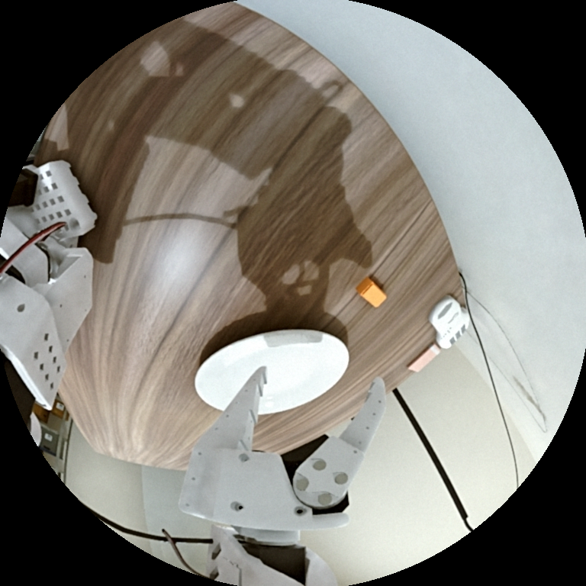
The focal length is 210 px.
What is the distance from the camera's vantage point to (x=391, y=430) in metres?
1.335

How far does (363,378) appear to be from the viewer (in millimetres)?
321

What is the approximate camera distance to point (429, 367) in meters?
1.347

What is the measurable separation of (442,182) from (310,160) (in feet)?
0.401

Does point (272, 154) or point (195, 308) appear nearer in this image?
point (272, 154)

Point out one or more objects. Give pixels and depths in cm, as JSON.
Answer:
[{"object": "remote control", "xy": [454, 325], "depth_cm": 28.6}, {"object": "notebook", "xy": [423, 362], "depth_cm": 36.8}, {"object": "orange block", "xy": [371, 293], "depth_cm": 17.8}]

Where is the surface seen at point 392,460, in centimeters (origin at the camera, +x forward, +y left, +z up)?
(117.1, -83.4, -140.3)

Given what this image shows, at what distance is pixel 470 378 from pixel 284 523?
1.766m

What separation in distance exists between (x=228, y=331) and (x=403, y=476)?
1.940 metres

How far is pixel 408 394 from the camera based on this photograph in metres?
1.387

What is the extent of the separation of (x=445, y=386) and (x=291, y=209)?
5.798ft

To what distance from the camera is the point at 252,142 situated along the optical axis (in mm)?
95

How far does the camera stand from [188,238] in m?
0.117

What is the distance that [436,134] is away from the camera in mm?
85

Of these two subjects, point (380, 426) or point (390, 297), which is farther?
point (380, 426)

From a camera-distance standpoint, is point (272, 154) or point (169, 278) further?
point (169, 278)

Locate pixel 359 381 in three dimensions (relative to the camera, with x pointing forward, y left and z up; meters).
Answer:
(0.321, -0.114, -0.153)

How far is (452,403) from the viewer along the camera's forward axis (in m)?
1.064
